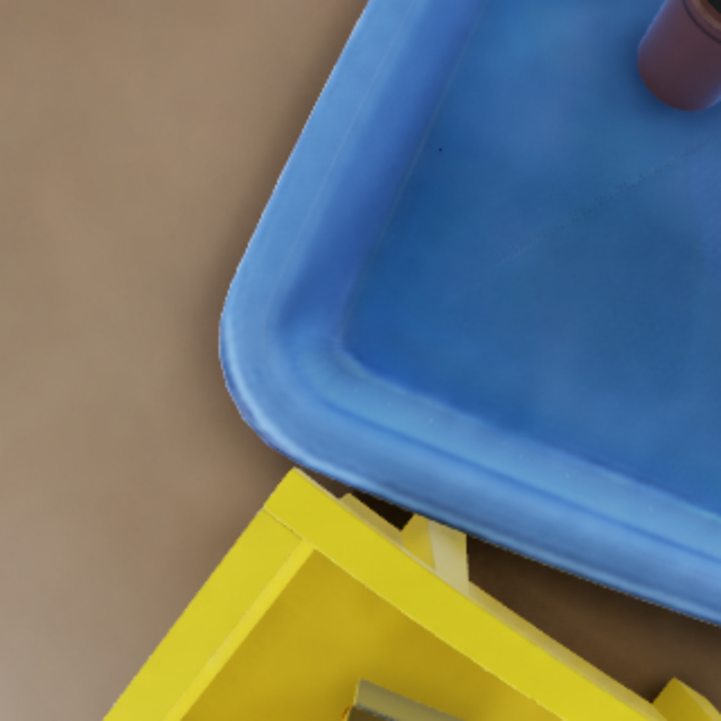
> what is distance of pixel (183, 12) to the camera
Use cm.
21.1 centimetres.
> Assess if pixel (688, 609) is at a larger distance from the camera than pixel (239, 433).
No.
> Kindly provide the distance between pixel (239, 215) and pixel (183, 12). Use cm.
7.1 centimetres.
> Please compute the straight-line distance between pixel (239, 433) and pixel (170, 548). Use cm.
3.9 centimetres.
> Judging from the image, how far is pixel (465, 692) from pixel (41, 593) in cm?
12.5 centimetres.
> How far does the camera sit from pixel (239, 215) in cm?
20.5 centimetres.
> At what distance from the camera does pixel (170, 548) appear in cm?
20.0 centimetres.
